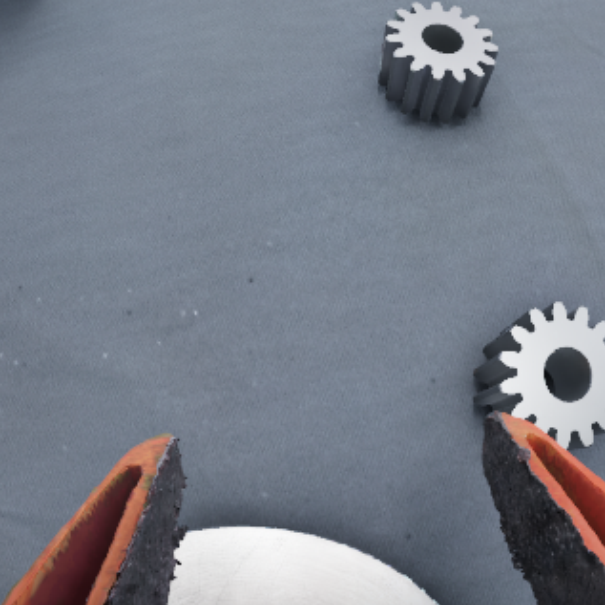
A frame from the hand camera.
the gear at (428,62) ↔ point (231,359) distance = 119 millimetres.
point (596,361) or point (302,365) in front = Point (596,361).
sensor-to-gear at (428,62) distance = 169 millimetres.
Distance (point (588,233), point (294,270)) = 108 millimetres.
